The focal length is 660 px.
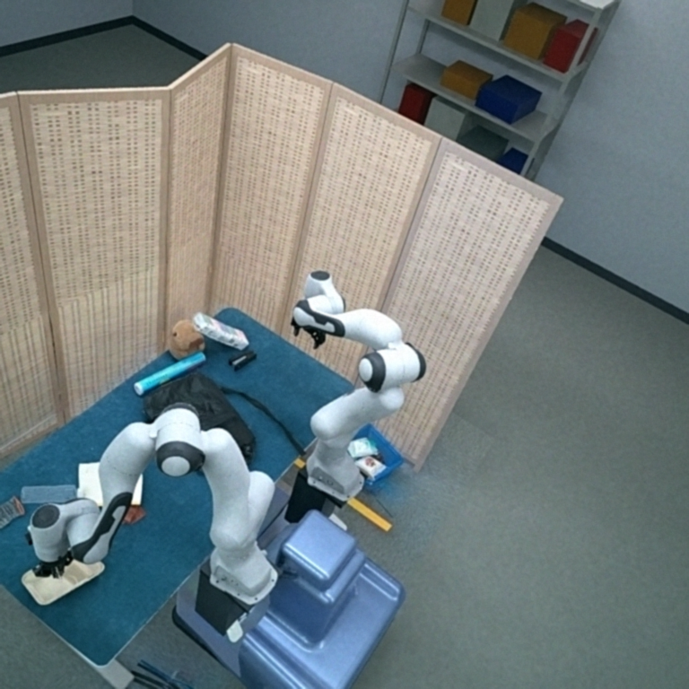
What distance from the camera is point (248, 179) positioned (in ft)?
9.687

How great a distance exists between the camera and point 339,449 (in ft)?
7.489

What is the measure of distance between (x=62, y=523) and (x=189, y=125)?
4.918 feet

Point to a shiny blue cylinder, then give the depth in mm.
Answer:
(176, 371), 2594 mm

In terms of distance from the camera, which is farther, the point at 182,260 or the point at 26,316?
the point at 182,260

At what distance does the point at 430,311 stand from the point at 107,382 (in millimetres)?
1543

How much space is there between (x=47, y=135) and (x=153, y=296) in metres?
0.871

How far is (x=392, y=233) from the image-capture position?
2.760 metres

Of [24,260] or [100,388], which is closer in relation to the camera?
[24,260]

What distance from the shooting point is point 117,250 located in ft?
8.538

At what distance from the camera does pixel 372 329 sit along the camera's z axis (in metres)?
1.985

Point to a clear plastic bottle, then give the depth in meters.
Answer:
(32, 495), 2.111 meters

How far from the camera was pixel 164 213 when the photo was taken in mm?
2576

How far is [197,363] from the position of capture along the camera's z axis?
266.0cm

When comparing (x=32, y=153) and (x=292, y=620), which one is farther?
(x=292, y=620)

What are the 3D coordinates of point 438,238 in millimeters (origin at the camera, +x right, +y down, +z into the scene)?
(375, -425, 2649)

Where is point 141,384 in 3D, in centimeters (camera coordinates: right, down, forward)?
(-76.9, 15.1, 250.6)

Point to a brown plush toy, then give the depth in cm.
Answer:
(184, 347), 260.0 cm

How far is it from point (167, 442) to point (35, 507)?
2.629ft

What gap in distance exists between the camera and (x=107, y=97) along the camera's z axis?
214.2cm
